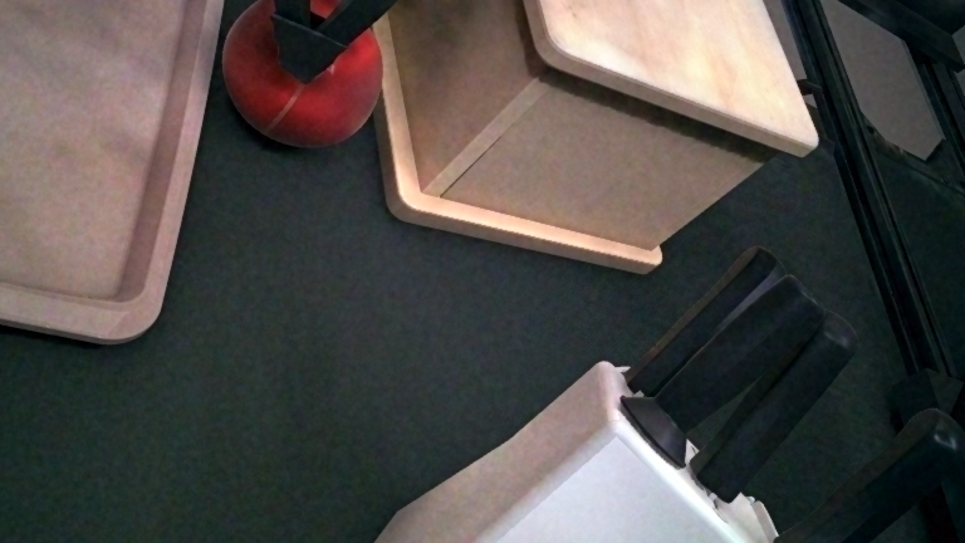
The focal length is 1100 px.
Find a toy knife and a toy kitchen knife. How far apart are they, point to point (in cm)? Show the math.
Toy knife: at (901, 459), depth ~ 26.9 cm
Toy kitchen knife: at (816, 372), depth ~ 27.6 cm
Gap across the image ~ 2.8 cm
Depth gap = 27.6 - 26.9 = 0.7 cm
Total distance = sqrt(gap across the image**2 + depth gap**2) = sqrt(2.8**2 + 0.7**2) = 2.9 cm
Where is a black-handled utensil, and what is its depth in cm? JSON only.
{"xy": [768, 337], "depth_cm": 26.8}
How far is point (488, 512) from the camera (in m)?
0.284
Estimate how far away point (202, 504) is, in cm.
34.2
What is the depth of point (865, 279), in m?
0.674
